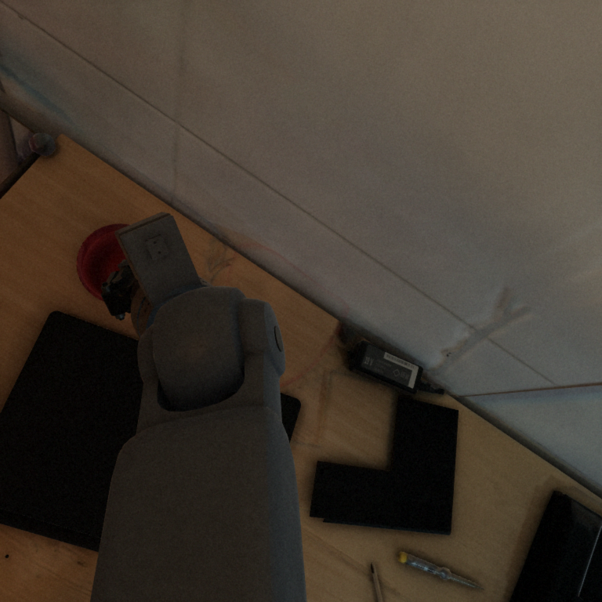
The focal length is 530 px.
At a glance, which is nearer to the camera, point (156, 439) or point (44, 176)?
point (156, 439)

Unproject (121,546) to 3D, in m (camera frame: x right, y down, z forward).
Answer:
(-0.089, 0.122, 0.265)

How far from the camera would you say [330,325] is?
77.2 centimetres

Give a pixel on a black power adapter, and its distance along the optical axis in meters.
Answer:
(404, 380), 0.754 meters

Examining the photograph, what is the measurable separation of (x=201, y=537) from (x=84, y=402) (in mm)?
434

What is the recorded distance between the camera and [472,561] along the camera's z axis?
2.468 ft

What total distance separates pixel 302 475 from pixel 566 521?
0.394 m

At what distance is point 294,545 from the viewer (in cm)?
28.3

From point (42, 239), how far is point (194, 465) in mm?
520

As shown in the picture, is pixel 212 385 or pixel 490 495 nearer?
pixel 212 385

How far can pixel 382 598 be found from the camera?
2.322 feet

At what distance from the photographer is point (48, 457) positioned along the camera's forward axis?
61.2cm

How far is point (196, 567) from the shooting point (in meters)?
0.248

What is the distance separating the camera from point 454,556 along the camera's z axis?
0.747 metres

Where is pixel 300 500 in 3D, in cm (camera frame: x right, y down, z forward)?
(-0.1, 26.5, 70.7)

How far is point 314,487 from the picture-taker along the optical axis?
700 millimetres

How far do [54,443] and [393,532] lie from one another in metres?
0.455

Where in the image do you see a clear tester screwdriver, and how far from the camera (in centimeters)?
(406, 556), 71.5 centimeters
